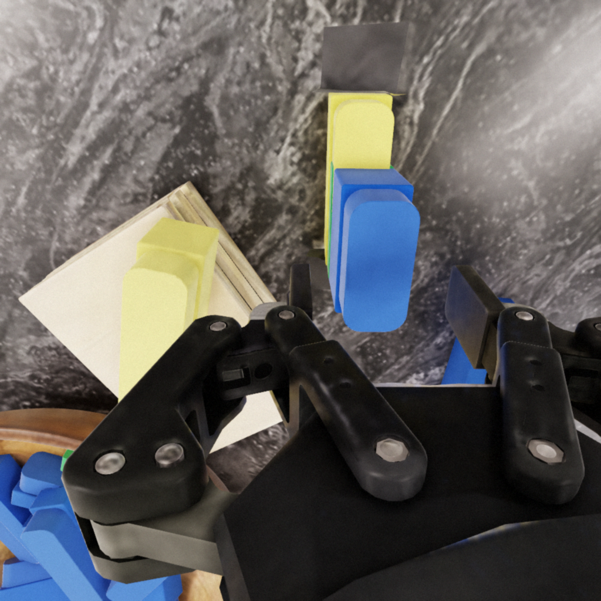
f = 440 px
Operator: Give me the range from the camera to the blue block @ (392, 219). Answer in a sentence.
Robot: The depth is 17.6 centimetres.
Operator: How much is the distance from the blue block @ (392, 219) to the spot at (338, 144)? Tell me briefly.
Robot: 6.2 centimetres
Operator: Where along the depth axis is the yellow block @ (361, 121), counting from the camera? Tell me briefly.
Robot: 21.1 centimetres or so.
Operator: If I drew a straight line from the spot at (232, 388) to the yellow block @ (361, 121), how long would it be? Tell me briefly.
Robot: Somewhere around 15.0 centimetres.
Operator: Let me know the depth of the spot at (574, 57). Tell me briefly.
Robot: Around 24.8 centimetres.
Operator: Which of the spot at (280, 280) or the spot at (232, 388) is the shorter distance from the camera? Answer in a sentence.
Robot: The spot at (232, 388) is nearer the lens.
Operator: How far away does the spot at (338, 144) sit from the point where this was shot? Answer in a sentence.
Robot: I'd say 21.7 centimetres.
